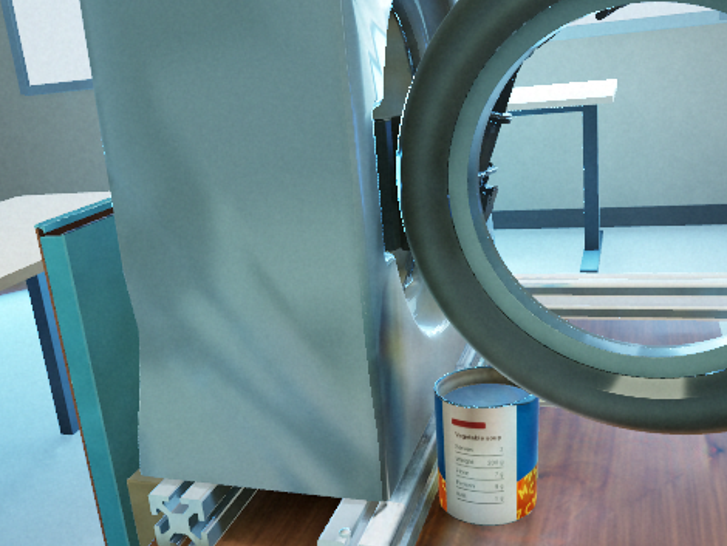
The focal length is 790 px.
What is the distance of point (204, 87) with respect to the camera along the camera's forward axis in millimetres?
414

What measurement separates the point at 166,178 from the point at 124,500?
380 millimetres

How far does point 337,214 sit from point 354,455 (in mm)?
142

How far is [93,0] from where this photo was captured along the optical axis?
419 mm

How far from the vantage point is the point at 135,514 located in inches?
26.72

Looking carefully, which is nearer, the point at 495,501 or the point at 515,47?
the point at 515,47

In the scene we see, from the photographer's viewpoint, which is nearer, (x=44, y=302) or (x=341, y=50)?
(x=341, y=50)

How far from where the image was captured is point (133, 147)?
438mm

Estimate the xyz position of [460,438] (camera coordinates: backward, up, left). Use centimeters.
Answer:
(-48.8, -10.2, -5.9)

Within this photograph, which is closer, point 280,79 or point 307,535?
point 280,79

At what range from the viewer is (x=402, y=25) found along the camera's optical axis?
0.631 m

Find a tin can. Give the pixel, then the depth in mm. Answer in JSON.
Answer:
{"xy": [491, 463], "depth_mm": 486}

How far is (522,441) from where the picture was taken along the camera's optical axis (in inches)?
19.19

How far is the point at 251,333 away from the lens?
45.0cm

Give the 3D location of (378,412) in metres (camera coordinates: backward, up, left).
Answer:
(-0.442, -0.078, -0.008)

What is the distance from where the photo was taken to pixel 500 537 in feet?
1.600

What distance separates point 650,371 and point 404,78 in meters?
0.366

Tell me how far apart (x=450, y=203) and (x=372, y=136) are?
0.055 metres
